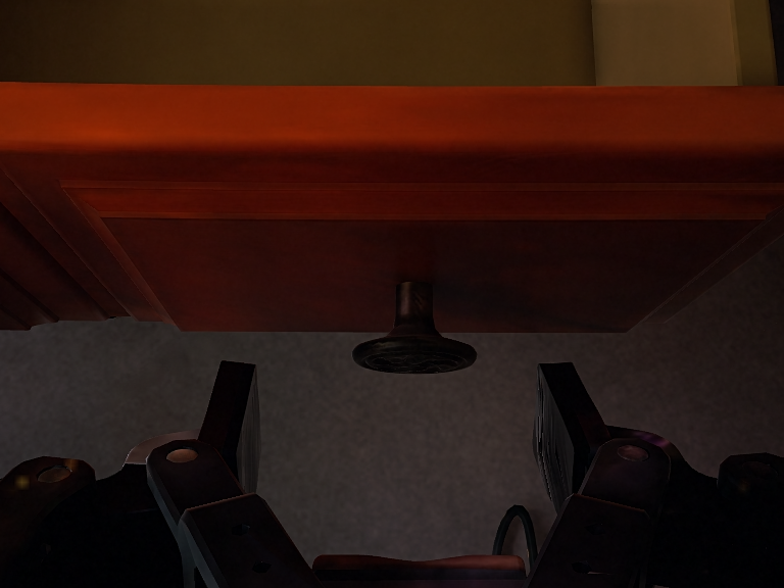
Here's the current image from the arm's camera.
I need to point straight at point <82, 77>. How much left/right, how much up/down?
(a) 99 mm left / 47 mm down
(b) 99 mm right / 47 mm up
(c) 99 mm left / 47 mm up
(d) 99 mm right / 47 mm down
c
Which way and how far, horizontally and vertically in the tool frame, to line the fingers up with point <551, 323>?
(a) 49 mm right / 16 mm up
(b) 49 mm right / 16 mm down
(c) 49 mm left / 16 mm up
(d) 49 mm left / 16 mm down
b
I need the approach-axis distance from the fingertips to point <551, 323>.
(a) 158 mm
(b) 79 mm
b
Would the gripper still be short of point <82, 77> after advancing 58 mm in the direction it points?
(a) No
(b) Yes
b
